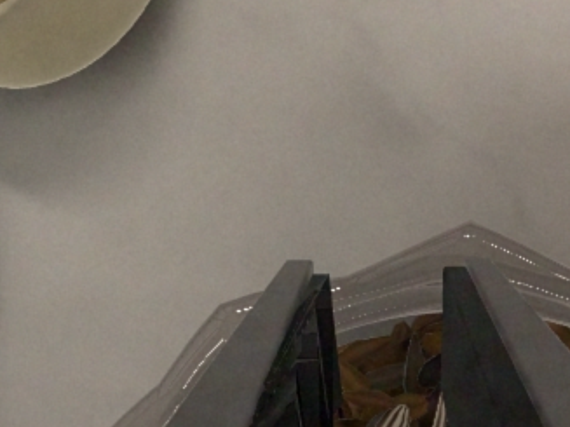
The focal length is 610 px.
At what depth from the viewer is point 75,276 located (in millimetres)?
168

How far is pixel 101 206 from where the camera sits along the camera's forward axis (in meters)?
0.165

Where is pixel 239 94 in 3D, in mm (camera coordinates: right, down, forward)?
(-12, -30, 156)

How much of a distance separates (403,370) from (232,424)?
4.22 inches

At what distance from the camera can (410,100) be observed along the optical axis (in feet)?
0.489

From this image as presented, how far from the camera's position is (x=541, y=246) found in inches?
5.75

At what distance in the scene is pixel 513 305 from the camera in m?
0.061

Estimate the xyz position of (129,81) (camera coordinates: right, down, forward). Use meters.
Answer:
(-0.043, -0.035, 0.161)

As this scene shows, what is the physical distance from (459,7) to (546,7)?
0.91 inches

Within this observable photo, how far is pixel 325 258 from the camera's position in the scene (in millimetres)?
155

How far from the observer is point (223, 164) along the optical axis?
15.8cm

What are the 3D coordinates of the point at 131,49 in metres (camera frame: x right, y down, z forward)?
(-0.043, -0.044, 0.160)

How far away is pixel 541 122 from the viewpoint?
144mm

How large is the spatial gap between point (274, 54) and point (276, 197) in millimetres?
36

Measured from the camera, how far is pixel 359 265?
154mm
